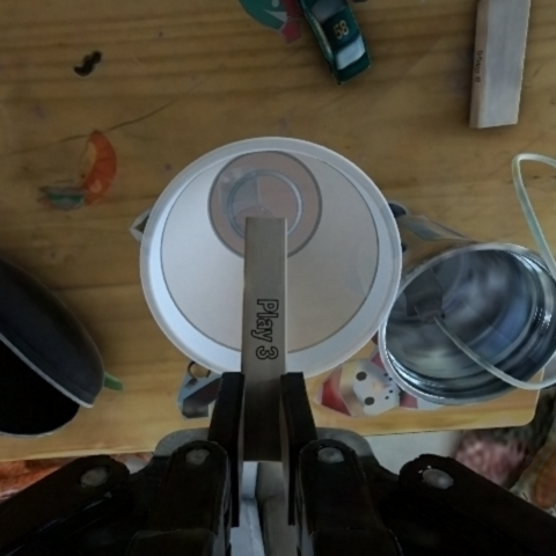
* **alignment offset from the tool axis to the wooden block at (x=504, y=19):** right: 149 mm; up: 165 mm
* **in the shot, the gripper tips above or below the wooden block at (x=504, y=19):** below
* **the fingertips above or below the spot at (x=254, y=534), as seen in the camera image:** above
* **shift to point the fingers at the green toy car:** right: 45 mm; up: 159 mm
